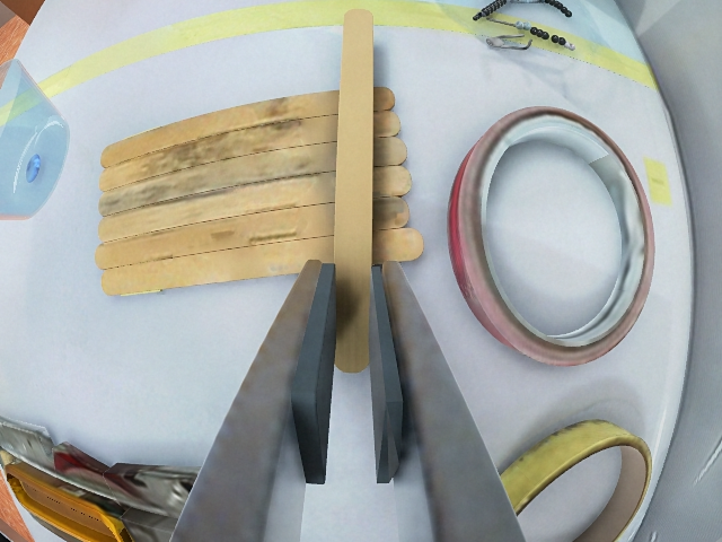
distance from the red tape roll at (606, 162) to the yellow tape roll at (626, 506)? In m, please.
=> 0.151
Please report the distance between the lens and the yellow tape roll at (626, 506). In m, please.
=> 0.082
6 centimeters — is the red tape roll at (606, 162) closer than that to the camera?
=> No.
